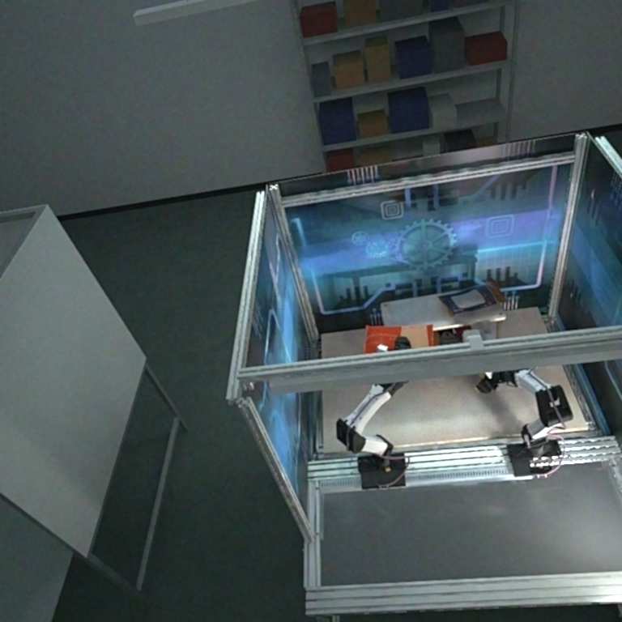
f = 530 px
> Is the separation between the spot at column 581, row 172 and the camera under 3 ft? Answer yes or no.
no
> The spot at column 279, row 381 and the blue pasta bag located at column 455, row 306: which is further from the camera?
the blue pasta bag located at column 455, row 306
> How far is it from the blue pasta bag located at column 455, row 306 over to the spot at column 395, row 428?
approx. 1.9 ft
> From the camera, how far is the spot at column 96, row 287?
approx. 8.4 ft
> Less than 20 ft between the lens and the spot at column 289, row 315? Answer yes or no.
yes
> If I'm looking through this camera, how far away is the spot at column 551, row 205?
approx. 7.3 ft
